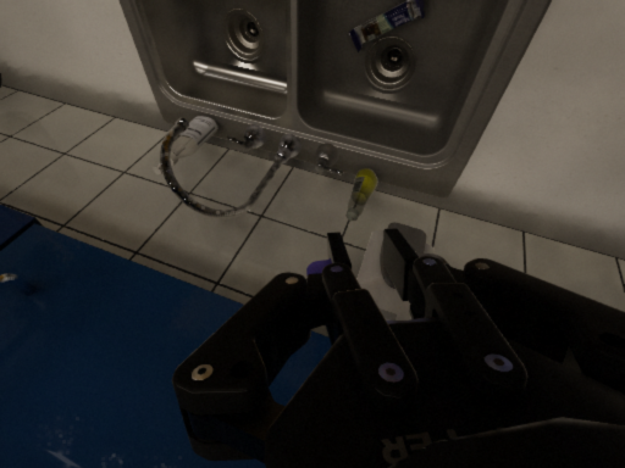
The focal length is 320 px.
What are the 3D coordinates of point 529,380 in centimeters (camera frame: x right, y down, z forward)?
(5.2, 3.5, 7.8)

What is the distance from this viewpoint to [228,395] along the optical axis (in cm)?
7.8

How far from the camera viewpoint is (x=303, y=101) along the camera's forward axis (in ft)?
2.582

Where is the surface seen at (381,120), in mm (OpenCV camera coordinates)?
(174, -288, 814)

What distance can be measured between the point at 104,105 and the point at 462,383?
4.040ft

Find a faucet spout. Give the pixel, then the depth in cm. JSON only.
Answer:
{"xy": [228, 213], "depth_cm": 65.6}

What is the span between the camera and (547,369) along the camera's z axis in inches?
3.17

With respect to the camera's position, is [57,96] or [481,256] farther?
[57,96]

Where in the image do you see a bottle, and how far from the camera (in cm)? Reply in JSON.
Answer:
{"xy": [358, 199], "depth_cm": 75.0}

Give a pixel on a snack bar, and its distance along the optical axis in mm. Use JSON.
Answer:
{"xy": [409, 9], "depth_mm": 636}

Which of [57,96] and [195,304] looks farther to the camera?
[57,96]

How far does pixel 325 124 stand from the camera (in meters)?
0.804

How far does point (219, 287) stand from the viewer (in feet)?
2.166

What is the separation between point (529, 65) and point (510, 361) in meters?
0.646

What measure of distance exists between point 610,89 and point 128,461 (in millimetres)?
773

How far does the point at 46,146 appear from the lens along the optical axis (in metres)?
0.918

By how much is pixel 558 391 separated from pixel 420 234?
1.881 feet

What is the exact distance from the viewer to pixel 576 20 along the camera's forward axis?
1.579 feet

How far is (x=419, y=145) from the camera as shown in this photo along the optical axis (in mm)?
764

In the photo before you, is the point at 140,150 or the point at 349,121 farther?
the point at 140,150
